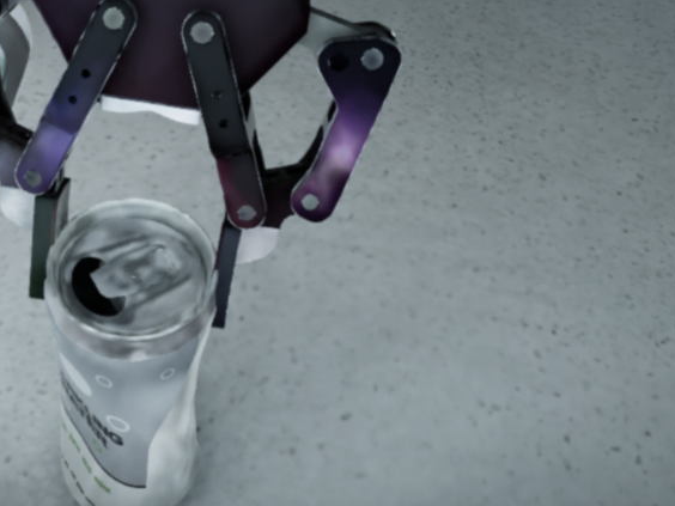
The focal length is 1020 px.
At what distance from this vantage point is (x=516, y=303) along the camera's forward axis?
0.550 metres

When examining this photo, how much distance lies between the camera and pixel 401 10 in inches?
27.23

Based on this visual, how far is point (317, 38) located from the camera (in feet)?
0.978

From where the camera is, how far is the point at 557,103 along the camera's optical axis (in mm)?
656

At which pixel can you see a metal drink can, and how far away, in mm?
(141, 464), 363 mm

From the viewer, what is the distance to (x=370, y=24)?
1.013 ft

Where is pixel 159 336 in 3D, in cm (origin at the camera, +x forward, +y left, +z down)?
(30.5, 5.4, 2.5)

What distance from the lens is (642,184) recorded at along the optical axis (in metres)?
0.622

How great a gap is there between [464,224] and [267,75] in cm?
15.6

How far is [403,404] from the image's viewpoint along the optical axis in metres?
0.499

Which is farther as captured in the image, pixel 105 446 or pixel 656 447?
pixel 656 447

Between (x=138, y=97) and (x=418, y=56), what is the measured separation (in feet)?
1.284

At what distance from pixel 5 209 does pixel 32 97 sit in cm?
29.3

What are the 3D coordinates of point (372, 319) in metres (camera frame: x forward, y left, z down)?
(0.528, -0.017, 0.034)

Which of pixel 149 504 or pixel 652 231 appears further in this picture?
pixel 652 231

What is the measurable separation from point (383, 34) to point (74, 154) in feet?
1.010

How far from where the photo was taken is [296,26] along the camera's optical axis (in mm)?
290
